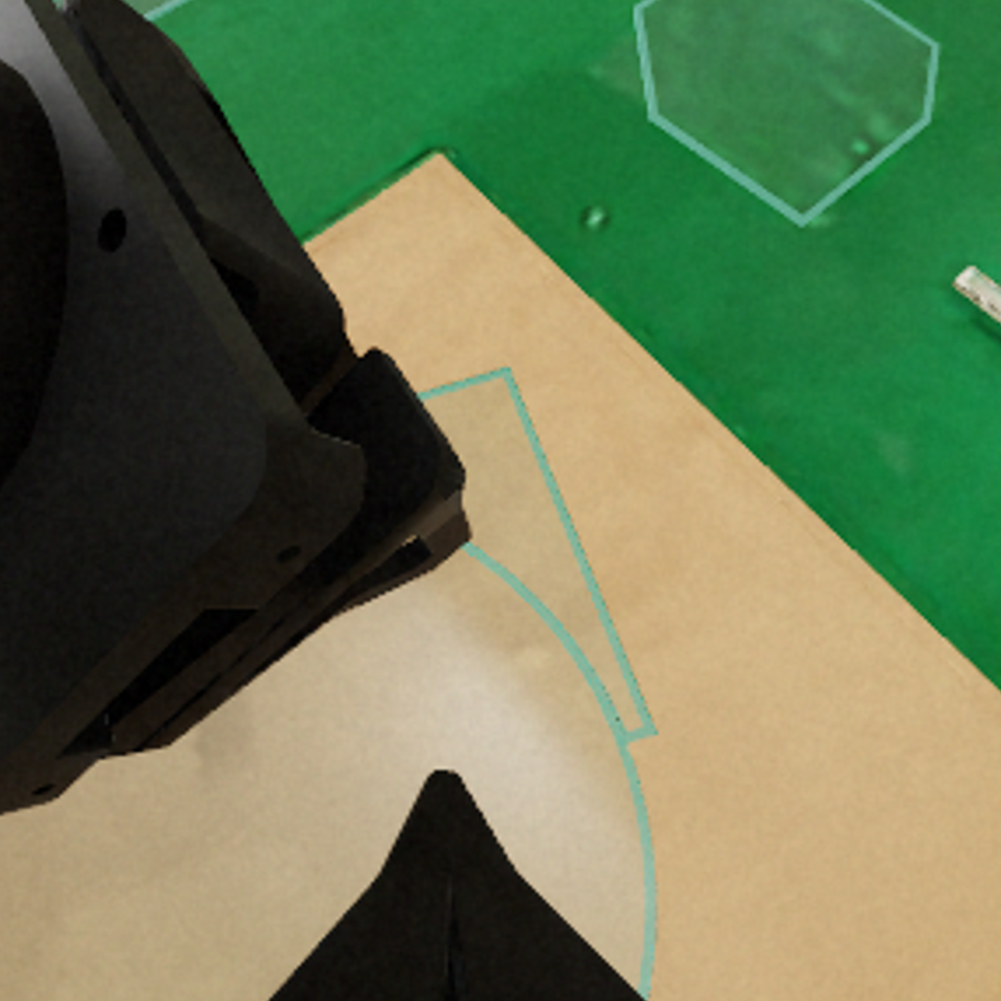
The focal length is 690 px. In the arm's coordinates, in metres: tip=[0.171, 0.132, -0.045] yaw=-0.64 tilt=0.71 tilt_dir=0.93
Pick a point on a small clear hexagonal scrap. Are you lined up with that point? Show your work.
Small clear hexagonal scrap: pixel (747, 75)
Going straight down, the gripper lands at: (443, 793)
Gap right in the picture ≈ 0.100 m
Gap up in the picture ≈ 0.211 m
Picture right, in the arm's axes = (cos(yaw), sin(yaw)) = (cos(-0.64), sin(-0.64)) = (0.802, -0.597)
Picture up, in the arm's axes = (-sin(yaw), cos(yaw)) = (0.597, 0.802)
Move = gap right × picture right + gap up × picture up = 0.100 × (0.802, -0.597) + 0.211 × (0.597, 0.802) = (0.206, 0.110) m
Goal = tip + move = (0.171, 0.132) + (0.206, 0.110) = (0.377, 0.242) m
Length of the move = √(0.206² + 0.110²) = 0.234 m
Lined up (within 0.02 m)? 0.234 ≥ 0.02, so no
